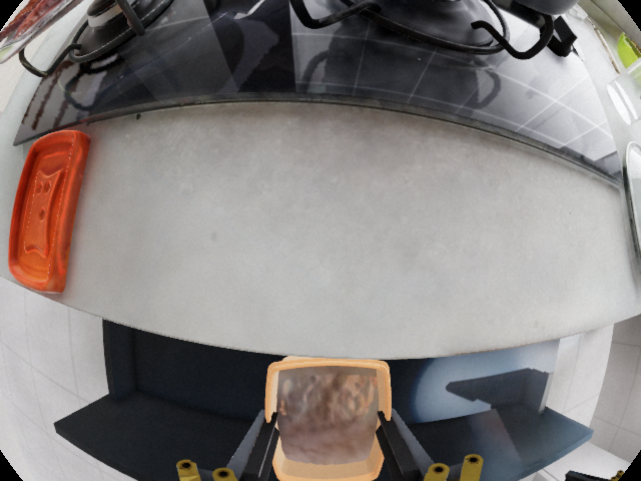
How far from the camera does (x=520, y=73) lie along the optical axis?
126 millimetres

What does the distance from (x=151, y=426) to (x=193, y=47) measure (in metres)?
0.40

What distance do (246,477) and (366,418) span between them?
0.10 meters

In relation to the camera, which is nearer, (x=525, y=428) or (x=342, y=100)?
(x=342, y=100)

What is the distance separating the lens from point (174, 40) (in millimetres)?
121

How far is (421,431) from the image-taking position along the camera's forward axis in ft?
0.95

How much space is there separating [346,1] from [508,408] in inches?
22.18

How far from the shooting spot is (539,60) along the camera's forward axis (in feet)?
0.43

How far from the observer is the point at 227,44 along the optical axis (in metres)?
0.12

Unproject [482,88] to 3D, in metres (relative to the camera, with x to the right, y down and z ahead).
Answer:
(0.098, -0.092, 0.121)

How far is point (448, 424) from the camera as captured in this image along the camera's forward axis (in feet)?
0.97

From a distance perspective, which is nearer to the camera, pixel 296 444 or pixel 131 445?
pixel 296 444

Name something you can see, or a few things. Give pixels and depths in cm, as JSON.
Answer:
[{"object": "orange plastic lid", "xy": [45, 212], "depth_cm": 10.4}, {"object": "stove burner grate", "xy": [129, 13], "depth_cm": 8.2}]

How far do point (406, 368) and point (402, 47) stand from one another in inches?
14.21

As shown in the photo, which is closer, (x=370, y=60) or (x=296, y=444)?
(x=370, y=60)

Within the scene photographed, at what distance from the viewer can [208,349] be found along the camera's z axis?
32.0cm

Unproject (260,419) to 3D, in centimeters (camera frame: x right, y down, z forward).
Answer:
(-3.8, 11.5, 13.9)

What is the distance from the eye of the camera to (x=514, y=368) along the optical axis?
12.75 inches
